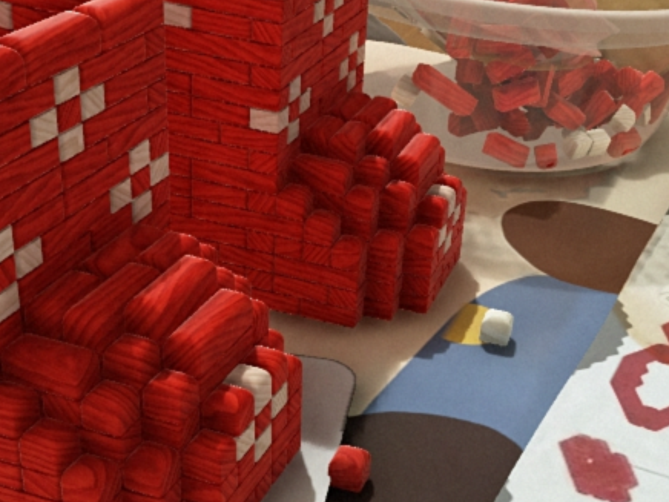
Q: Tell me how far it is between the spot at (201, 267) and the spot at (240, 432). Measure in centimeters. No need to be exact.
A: 3 centimeters
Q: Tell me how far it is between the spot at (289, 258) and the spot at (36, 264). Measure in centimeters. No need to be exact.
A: 10 centimeters
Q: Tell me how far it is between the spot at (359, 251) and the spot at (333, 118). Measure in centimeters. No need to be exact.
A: 4 centimeters
